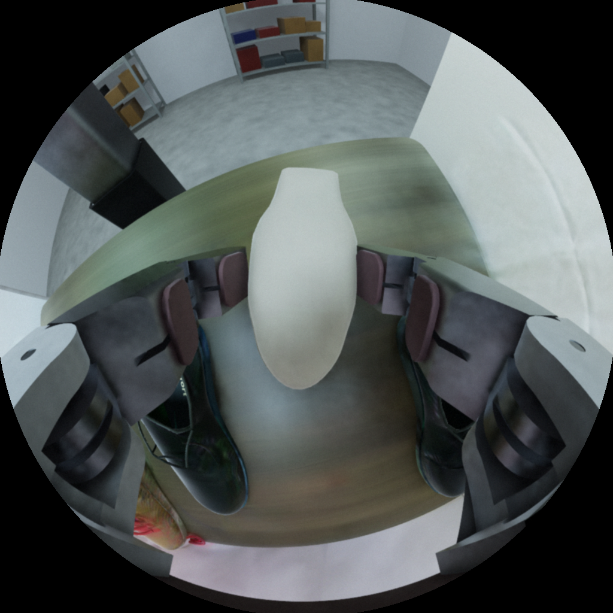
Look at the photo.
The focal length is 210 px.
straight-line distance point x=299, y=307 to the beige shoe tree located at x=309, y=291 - 1.0 cm
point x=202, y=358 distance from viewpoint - 21.3 cm
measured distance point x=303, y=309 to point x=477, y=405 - 9.2 cm
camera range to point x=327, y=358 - 12.0 cm
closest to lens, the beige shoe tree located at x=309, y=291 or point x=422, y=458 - The beige shoe tree located at x=309, y=291
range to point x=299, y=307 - 11.5 cm
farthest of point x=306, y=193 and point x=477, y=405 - Point x=306, y=193
